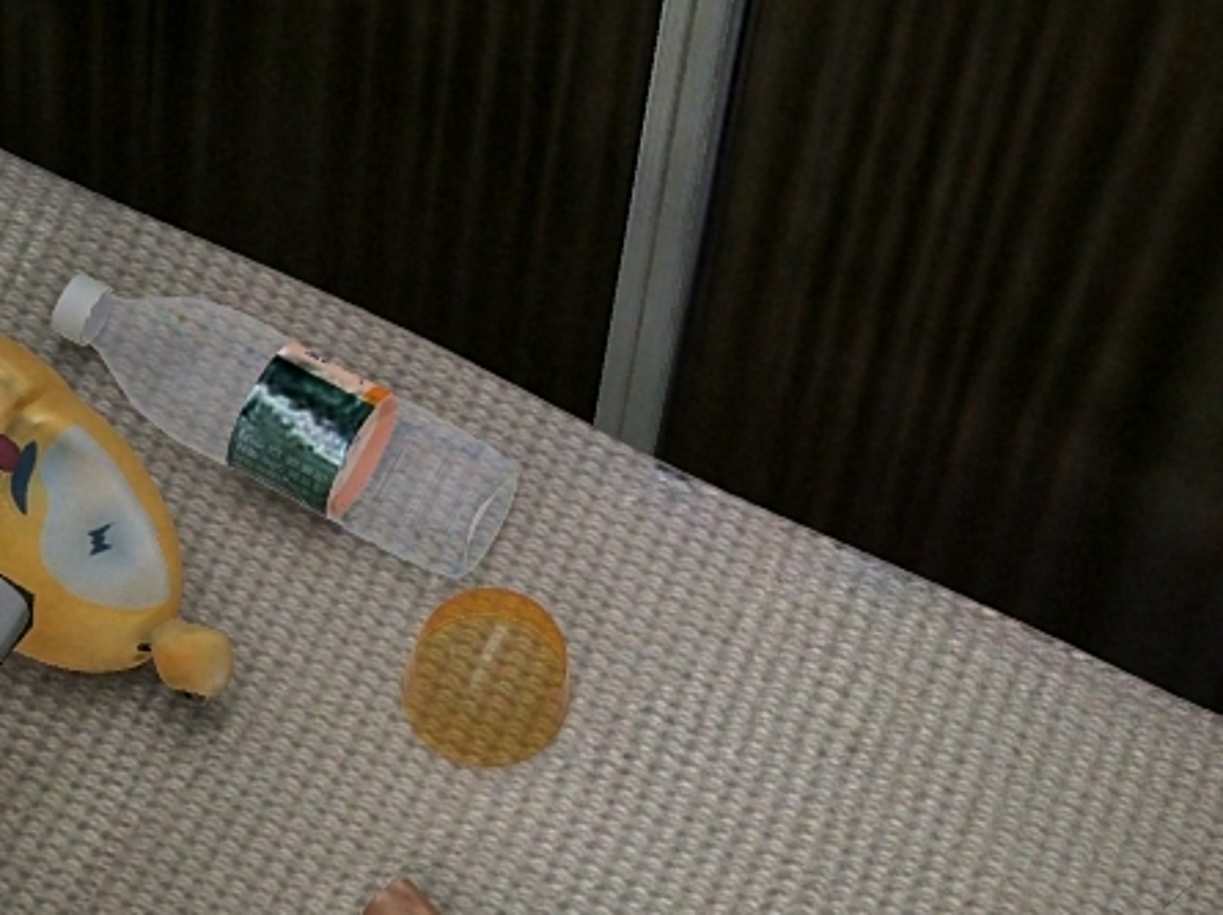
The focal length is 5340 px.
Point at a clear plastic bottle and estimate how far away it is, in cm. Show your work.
Position in the image: (432, 468)
Edge pixels: (90, 314), (499, 528)
Apparent size = √((499 − 90)² + (528 − 314)²) = 462 px
Real size ≈ 20.9 cm
Depth = focal length × real size / apparent size = 5340 × 20.9 / 462 = 241.6 cm
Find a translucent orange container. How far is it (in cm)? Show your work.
Position in the image: (485, 696)
Edge pixels: (486, 588), (486, 766)
Apparent size = 766 − 588 = 178 px
Real size ≈ 8.0 cm
Depth = focal length × real size / apparent size = 5340 × 8.0 / 178 = 240.0 cm
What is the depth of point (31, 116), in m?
2.673
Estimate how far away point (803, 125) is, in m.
2.445
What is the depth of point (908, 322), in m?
2.542
